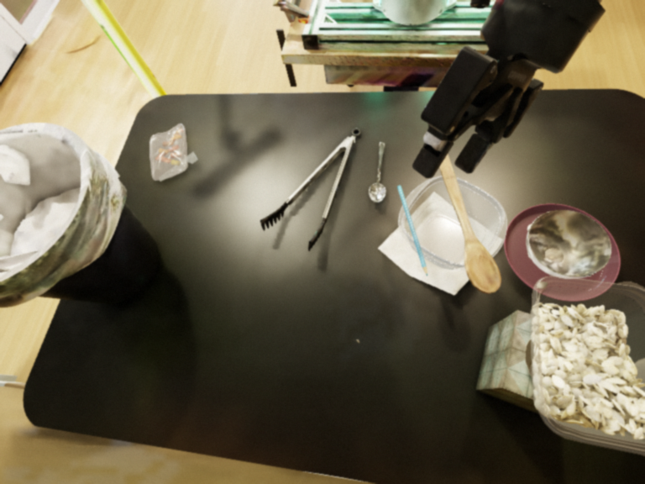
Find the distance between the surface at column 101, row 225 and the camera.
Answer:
About 52.8 cm
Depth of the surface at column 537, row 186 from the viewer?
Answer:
About 70.6 cm
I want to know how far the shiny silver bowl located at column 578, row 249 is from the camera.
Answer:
About 62.5 cm
